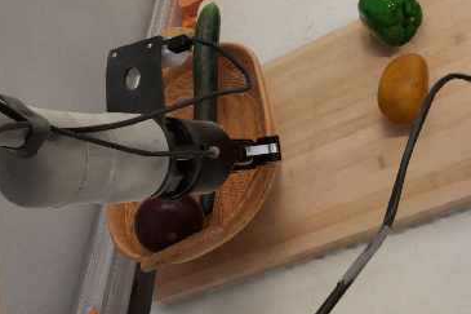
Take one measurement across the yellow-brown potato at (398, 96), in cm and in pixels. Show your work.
True span ≈ 9.3 cm
Edge pixels: (387, 121), (418, 54)
Span in pixels = √((418 − 387)² + (121 − 54)²) = 74 px
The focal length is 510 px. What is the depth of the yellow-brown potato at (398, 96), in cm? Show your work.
Distance = focal length × true span / span in pixels = 510 × 9.3 / 74 = 64.1 cm
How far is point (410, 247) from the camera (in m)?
0.567
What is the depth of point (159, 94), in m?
0.438
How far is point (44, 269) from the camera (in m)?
0.803
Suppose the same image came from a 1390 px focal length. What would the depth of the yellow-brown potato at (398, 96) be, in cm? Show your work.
Distance = focal length × true span / span in pixels = 1390 × 9.3 / 74 = 174.7 cm
